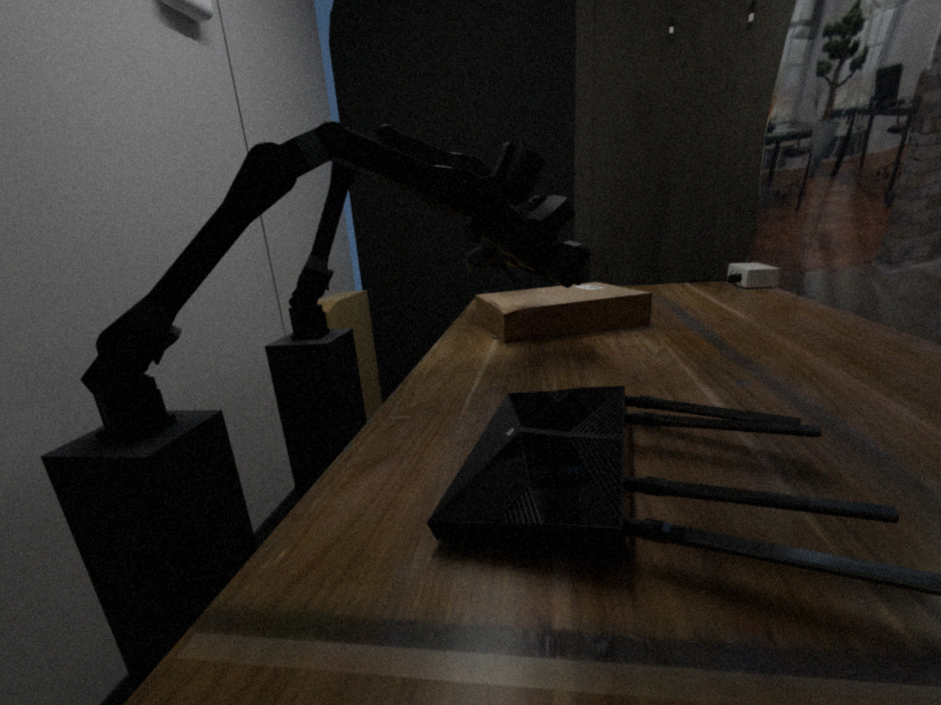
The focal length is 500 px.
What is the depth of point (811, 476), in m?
0.40
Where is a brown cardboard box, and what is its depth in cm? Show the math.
Location: (601, 312)
Opposite edges: (476, 320), (651, 302)
Span in pixels = sqrt((651 - 476)^2 + (320 - 302)^2) = 176 px
Real span ≈ 33.4 cm
Depth = focal length * real span / span in pixels = 500 * 33.4 / 176 = 94.9 cm
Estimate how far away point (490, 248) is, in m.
1.06
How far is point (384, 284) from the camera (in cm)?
265.9
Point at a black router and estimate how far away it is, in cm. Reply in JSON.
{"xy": [546, 479], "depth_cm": 36.4}
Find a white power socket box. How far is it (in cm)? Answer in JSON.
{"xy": [761, 273], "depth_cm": 116.4}
